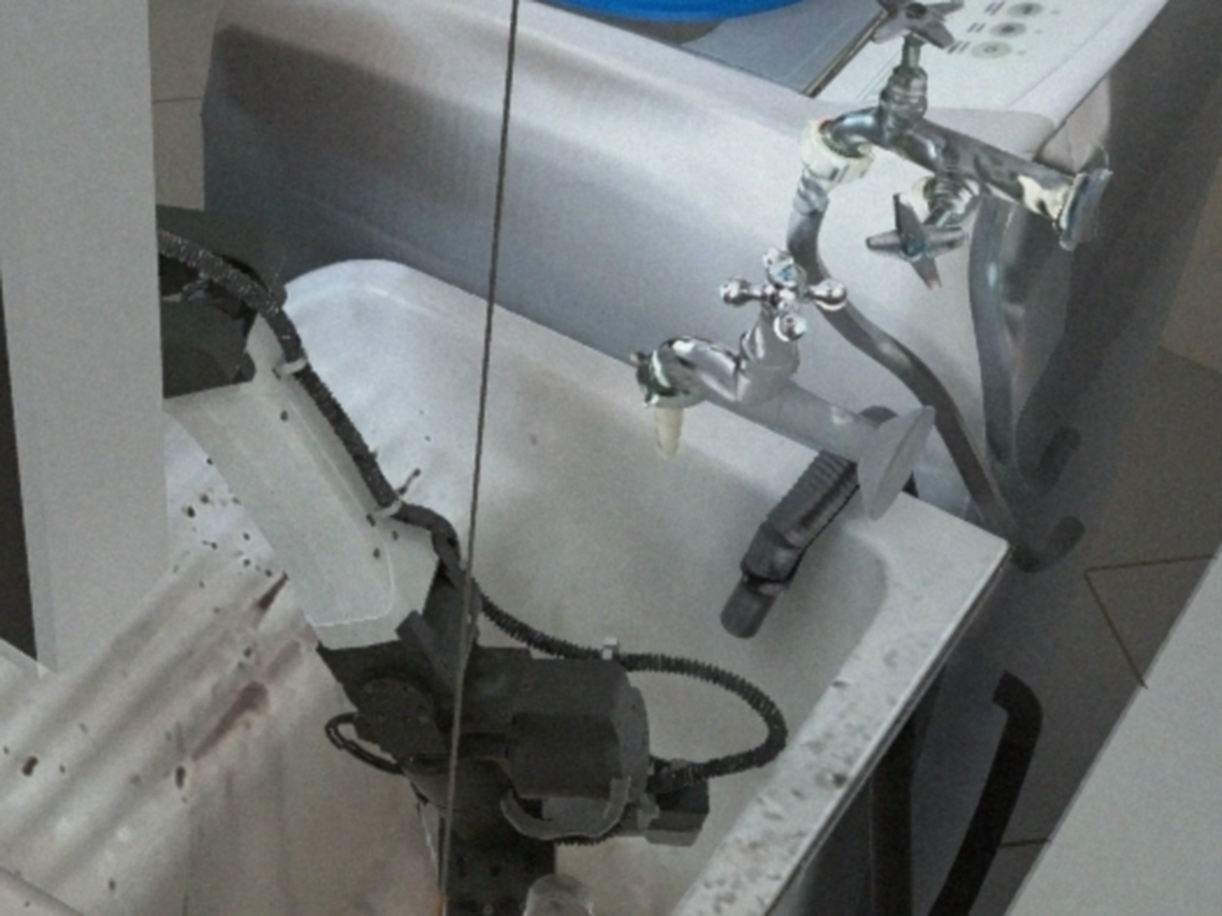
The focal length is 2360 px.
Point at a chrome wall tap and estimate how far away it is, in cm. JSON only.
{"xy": [680, 381], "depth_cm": 104.5}
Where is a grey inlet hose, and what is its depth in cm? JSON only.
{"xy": [993, 212], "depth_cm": 128.9}
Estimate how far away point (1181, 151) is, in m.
1.628
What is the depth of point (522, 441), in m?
1.493
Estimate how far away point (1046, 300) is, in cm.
140.5
